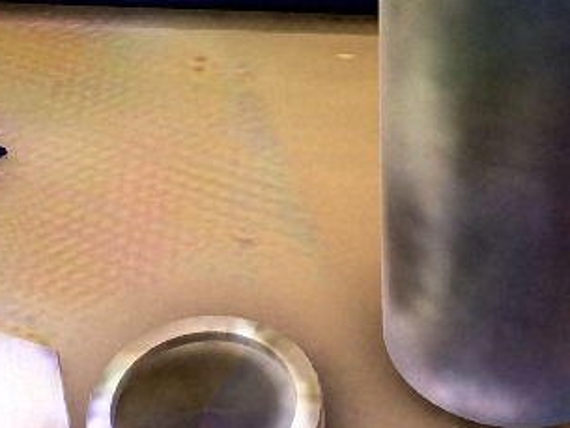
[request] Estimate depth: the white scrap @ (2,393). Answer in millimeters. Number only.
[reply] 228
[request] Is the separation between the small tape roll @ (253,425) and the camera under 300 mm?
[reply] Yes.
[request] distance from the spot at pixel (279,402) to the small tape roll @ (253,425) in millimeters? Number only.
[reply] 8
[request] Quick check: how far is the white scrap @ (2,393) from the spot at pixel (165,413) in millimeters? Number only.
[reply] 43
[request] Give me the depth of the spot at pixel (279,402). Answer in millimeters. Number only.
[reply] 216
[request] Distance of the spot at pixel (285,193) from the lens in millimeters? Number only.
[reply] 281
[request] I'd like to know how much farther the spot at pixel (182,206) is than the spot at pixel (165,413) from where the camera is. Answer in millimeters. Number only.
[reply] 64
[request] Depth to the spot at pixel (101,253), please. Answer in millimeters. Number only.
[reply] 266
